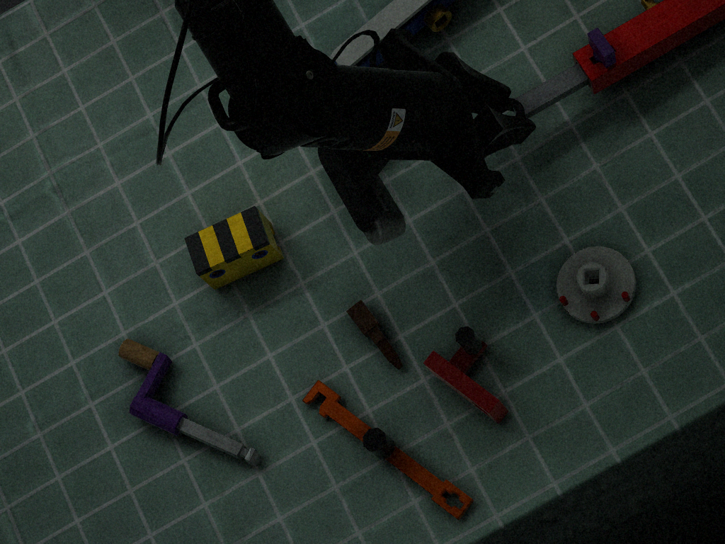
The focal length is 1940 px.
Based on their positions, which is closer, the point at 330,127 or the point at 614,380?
the point at 330,127

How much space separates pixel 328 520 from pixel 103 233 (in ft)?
1.01

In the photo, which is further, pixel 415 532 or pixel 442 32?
pixel 442 32

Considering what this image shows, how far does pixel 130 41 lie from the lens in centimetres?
159.3

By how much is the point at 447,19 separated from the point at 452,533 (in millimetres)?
402

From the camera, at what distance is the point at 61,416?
1.50 m

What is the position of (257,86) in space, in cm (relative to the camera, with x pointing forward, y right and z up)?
(125.0, -6.8, 11.9)

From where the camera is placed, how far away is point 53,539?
147.2cm

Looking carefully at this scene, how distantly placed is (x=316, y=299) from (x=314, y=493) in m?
0.15

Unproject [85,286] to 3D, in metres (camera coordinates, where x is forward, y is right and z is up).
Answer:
(1.533, -0.219, -0.011)

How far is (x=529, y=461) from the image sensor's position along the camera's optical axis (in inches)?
54.54

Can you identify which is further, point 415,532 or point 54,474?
point 54,474

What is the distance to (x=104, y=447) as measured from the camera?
1.48 metres

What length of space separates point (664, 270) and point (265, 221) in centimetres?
30.5

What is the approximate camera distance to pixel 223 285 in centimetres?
149.8

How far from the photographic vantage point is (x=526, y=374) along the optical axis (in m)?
1.41

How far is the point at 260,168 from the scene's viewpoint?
4.994ft
